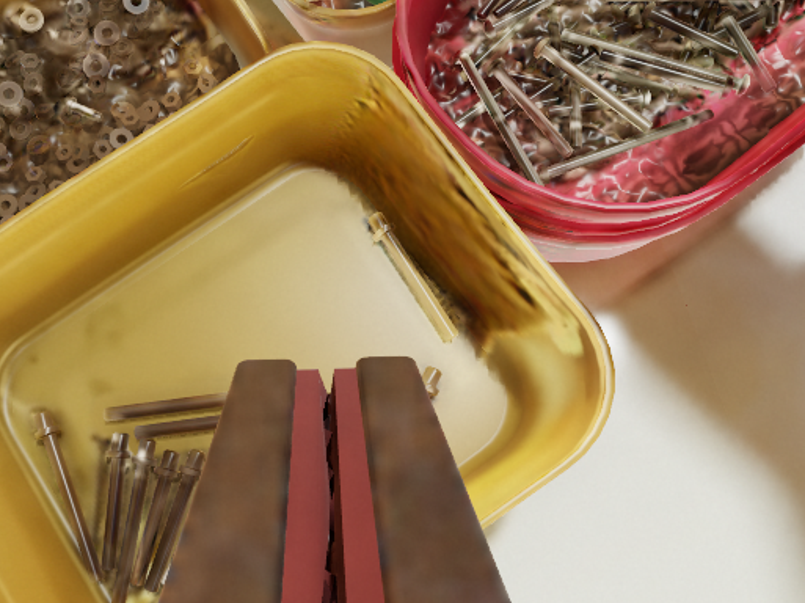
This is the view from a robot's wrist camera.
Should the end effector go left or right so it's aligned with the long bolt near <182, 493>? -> Left!
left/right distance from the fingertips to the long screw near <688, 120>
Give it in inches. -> It's 5 in right.
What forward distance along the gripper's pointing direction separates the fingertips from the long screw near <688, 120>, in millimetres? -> 217 mm or so.
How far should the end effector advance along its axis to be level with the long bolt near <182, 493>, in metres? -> 0.18 m or so.
